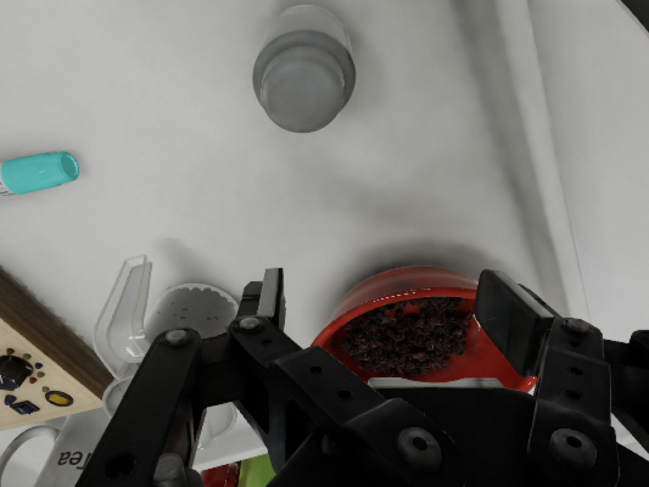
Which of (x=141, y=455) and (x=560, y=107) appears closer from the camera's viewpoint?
(x=141, y=455)

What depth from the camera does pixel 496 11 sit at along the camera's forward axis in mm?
180

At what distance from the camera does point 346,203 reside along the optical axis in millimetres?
266

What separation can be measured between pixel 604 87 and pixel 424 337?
0.19 meters

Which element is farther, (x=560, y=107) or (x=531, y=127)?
(x=560, y=107)

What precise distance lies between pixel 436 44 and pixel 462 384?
177mm

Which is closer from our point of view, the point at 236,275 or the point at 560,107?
the point at 560,107

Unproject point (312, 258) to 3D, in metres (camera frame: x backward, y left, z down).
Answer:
(-0.294, 0.009, 0.011)

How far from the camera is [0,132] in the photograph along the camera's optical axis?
9.11 inches

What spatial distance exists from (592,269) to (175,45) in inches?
12.47

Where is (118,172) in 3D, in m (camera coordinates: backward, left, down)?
(-0.249, 0.128, -0.044)

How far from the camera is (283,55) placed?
0.504 ft

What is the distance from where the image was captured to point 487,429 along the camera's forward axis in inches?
3.26

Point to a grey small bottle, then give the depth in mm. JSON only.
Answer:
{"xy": [298, 82], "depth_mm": 150}

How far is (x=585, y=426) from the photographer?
7.3 cm

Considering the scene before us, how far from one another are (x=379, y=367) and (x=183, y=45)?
10.69 inches

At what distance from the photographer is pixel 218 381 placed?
0.346 feet

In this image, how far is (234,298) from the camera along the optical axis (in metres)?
0.32
